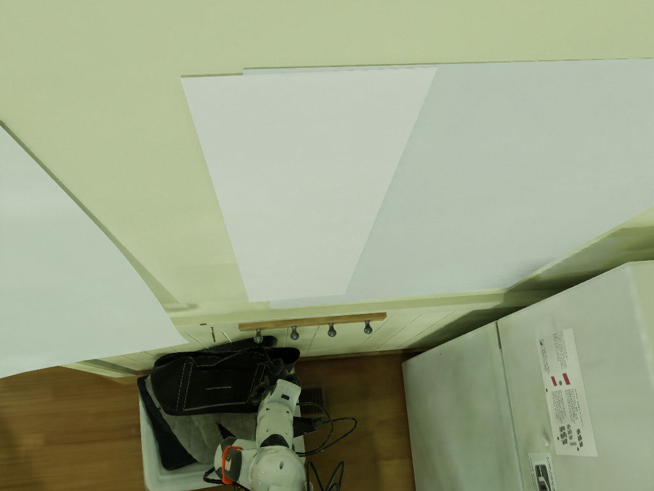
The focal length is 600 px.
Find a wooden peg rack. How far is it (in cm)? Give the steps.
Position in the image: (310, 322)
Edges: (238, 327), (386, 316)
Span in pixels = sqrt((386 - 238)^2 + (327 - 316)^2) = 148 px
Real span: about 31.9 cm
Depth = focal length * real span / span in pixels = 600 * 31.9 / 148 = 129.3 cm
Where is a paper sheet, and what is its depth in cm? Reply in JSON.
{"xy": [320, 137], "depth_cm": 47.3}
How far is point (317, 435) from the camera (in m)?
2.33
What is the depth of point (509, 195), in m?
0.65
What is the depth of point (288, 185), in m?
0.56
